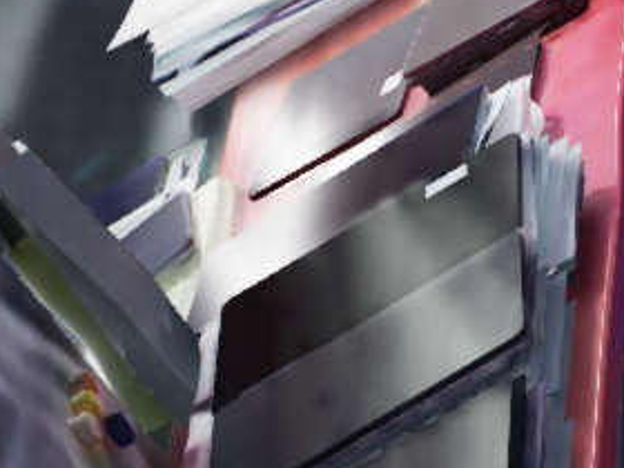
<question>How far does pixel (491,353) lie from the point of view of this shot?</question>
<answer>roughly 3.48 metres</answer>
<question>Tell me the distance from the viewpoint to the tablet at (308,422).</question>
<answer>roughly 3.58 metres</answer>
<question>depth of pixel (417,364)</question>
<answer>roughly 3.54 metres</answer>
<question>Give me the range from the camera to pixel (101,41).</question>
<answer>roughly 5.28 metres</answer>
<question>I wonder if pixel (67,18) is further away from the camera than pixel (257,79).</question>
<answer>yes</answer>
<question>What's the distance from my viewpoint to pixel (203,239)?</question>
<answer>roughly 4.23 metres</answer>
